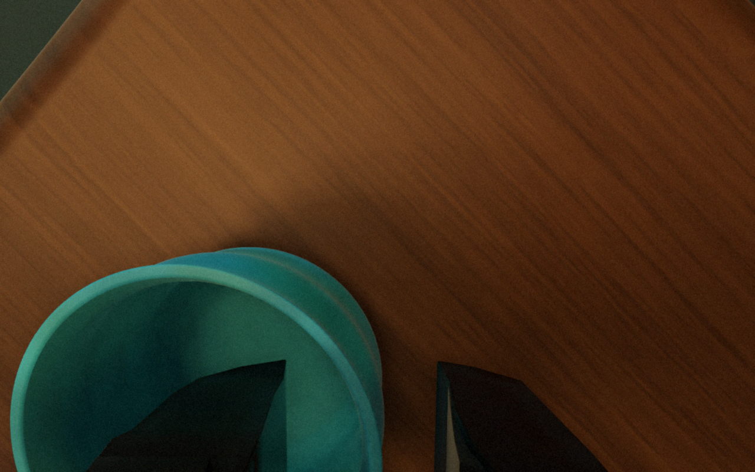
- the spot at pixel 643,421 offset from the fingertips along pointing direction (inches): 1
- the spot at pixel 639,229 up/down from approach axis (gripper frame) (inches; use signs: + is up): 1
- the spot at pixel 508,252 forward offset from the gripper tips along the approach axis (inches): 1
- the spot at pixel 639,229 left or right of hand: right
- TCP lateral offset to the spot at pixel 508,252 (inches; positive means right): 1
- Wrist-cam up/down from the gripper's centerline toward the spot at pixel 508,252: up
